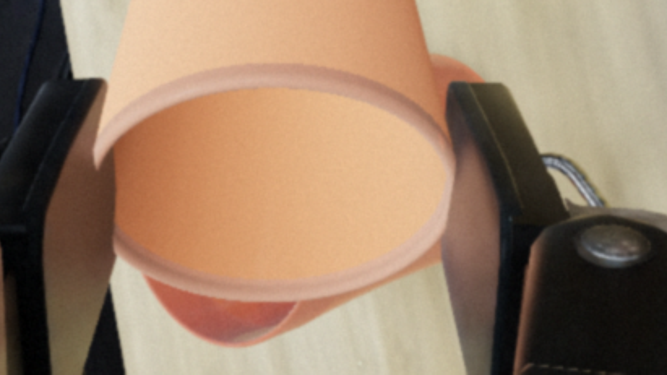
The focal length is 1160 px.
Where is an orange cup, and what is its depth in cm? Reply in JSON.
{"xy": [331, 181], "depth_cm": 14.7}
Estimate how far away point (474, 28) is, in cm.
31.8
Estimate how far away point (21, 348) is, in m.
0.096
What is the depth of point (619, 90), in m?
0.286
